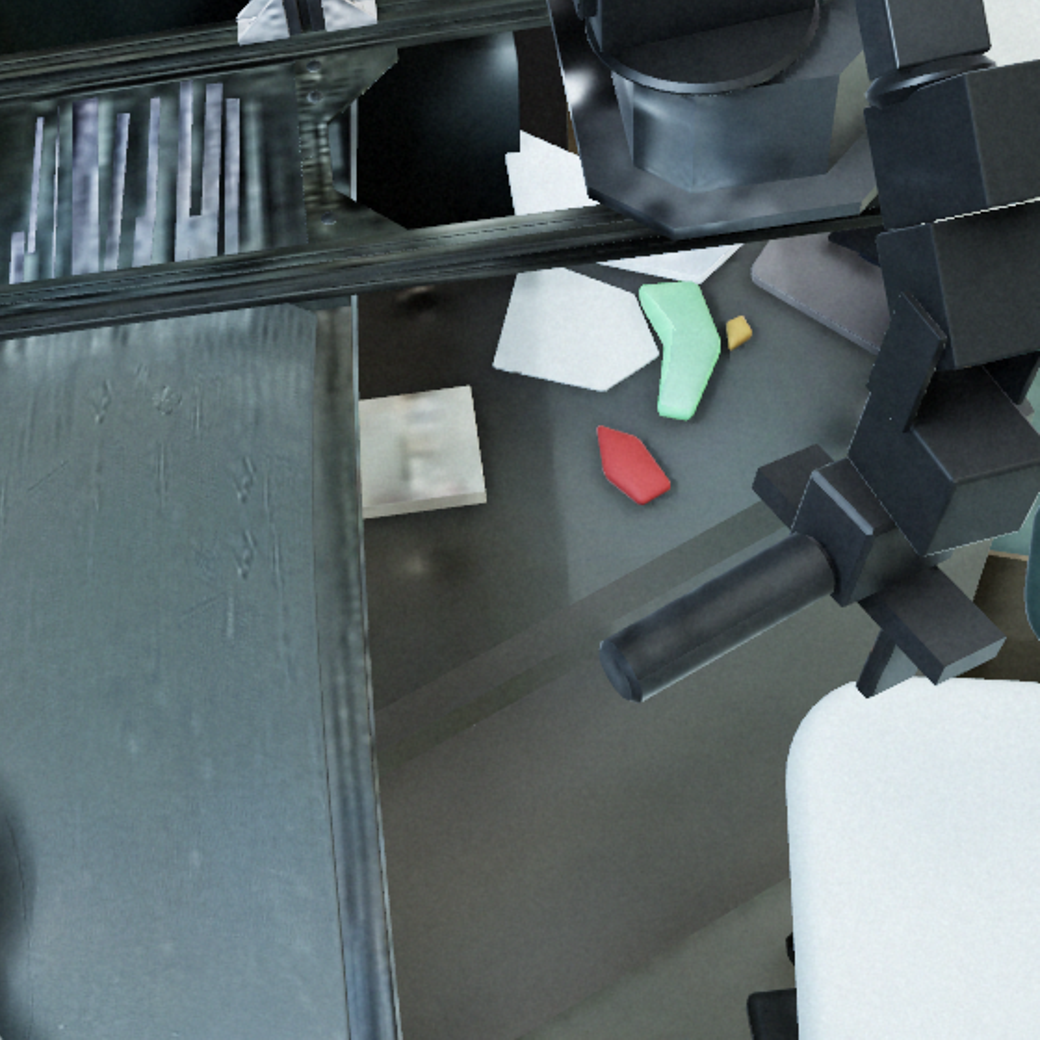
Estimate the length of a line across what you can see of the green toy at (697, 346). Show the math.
Physical size ≈ 3.3 cm
Edges: (663, 352), (720, 343)
Size in the image = √((720 - 663)² + (352 - 343)²) = 58 px
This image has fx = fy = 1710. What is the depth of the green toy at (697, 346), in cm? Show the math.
Depth = focal length · physical size / size in the image = 1710 · 3.3 / 58 = 97.3 cm
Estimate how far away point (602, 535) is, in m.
0.916
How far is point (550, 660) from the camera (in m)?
0.914
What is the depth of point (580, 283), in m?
1.013
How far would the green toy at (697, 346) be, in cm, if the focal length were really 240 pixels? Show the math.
Depth = focal length · physical size / size in the image = 240 · 3.3 / 58 = 13.7 cm
